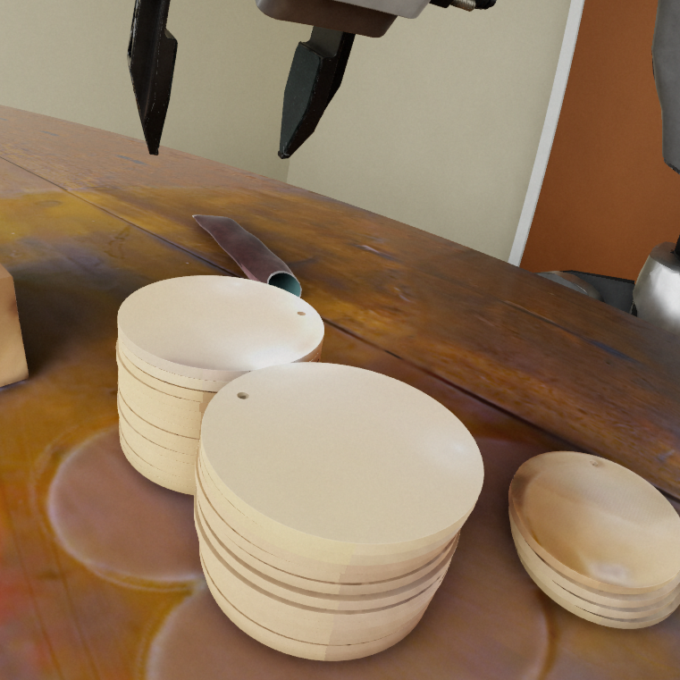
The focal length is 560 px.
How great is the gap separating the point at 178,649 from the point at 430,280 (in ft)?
0.75

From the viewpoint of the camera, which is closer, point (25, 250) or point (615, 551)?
point (615, 551)

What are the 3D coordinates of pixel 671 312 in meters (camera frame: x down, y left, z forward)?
(-0.020, -0.228, 0.336)

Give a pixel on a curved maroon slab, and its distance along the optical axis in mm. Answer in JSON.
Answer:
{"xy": [245, 247], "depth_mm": 254}

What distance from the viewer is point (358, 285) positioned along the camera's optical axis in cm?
25.8

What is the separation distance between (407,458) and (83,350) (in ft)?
0.41

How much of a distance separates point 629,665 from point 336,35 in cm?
23.4

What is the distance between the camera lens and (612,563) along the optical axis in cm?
10.5

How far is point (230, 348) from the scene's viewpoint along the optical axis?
11.2 centimetres

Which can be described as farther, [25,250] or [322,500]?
[25,250]

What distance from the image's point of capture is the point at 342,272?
0.27m

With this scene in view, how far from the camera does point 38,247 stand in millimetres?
241

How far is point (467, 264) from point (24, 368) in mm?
249

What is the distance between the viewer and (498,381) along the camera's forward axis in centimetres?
19.6

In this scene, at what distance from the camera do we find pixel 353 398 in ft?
0.34

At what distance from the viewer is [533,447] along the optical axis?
161 millimetres

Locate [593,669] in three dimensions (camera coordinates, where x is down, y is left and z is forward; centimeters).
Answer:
(6.7, -5.1, 9.1)
